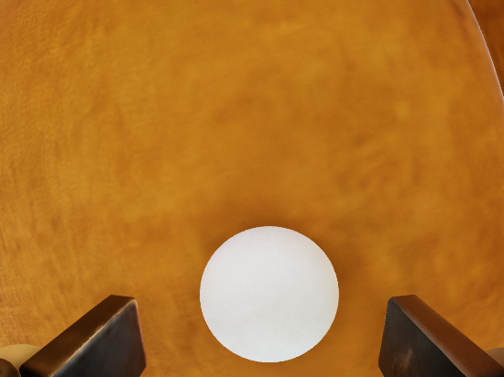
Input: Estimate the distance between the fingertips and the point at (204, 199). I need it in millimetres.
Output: 44
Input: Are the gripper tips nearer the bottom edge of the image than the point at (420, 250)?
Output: yes
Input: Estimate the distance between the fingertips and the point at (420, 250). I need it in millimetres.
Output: 61
